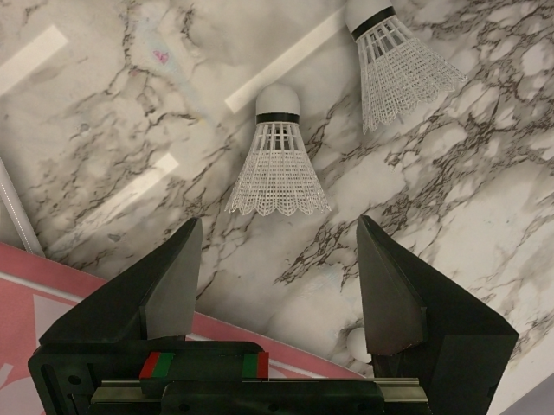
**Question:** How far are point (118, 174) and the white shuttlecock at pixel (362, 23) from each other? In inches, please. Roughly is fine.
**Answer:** 7

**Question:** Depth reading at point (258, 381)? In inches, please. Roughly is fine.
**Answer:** 3

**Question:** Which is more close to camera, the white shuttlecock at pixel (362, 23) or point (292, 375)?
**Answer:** white shuttlecock at pixel (362, 23)

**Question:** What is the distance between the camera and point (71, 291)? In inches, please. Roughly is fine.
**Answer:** 7

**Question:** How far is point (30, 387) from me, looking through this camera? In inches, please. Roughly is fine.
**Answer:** 7

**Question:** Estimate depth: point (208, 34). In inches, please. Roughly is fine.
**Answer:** 8

